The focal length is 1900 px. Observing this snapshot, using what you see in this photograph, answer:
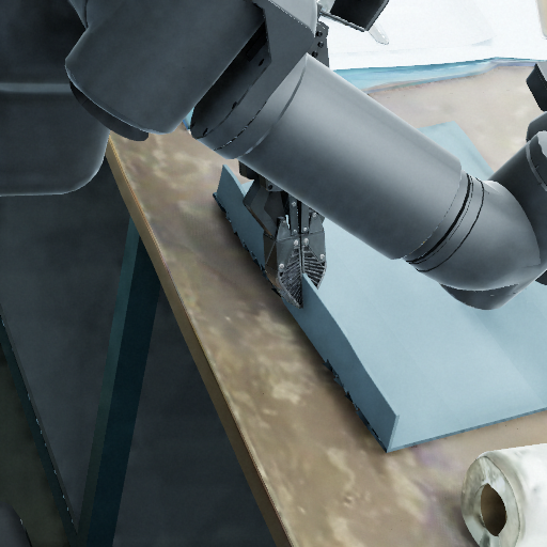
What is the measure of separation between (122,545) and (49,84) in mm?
1135

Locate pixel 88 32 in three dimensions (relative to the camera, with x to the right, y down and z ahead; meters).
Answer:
(-0.120, -0.155, 1.224)

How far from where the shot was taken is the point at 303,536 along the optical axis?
1548 mm

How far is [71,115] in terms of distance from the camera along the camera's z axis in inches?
56.03

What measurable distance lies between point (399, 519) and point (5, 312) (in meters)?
1.207

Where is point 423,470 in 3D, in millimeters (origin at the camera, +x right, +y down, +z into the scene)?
(129, 169, 1630)

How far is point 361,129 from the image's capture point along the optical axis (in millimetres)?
1245

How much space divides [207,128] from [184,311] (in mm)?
512

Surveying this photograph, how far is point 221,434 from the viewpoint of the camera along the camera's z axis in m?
2.572

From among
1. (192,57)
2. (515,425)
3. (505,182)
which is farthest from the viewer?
(515,425)

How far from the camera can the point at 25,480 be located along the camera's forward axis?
2.621 m

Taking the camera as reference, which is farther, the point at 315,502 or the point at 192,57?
the point at 315,502

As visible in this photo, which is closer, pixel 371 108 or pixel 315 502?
pixel 371 108

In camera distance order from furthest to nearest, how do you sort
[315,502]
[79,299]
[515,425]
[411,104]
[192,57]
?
[79,299] > [411,104] > [515,425] > [315,502] > [192,57]

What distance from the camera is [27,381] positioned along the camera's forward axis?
258.4 centimetres

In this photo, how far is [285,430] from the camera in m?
1.638

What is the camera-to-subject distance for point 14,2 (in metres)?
1.291

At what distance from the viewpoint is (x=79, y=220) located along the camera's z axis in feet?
9.381

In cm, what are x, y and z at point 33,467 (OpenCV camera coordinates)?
(-33.4, 27.0, 264.1)

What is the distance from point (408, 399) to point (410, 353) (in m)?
0.061

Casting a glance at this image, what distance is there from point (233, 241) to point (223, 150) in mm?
579

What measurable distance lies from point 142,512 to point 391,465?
2.848 ft

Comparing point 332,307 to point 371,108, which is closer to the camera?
point 371,108
